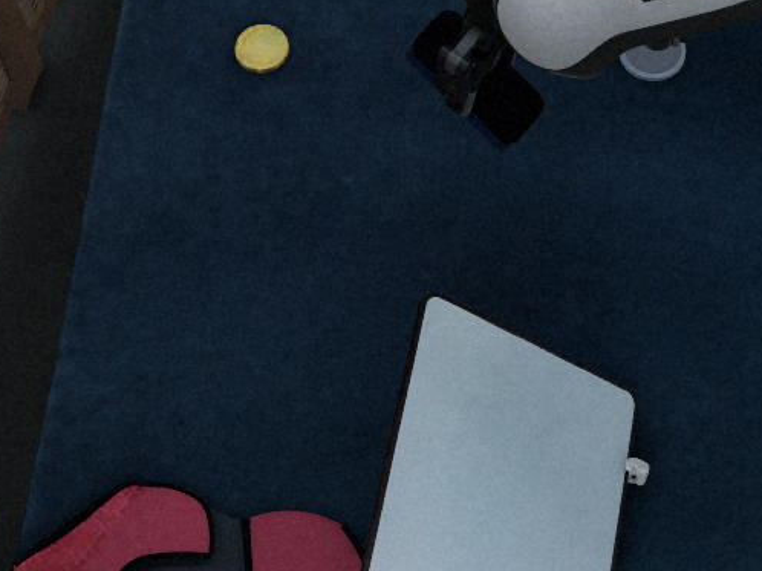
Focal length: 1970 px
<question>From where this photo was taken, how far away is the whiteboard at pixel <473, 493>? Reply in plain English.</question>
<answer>Close to 144 centimetres.</answer>
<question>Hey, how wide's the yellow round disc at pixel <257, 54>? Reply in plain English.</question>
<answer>I'd say 5 centimetres.</answer>
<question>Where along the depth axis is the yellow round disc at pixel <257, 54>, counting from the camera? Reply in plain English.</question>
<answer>Approximately 177 centimetres.</answer>
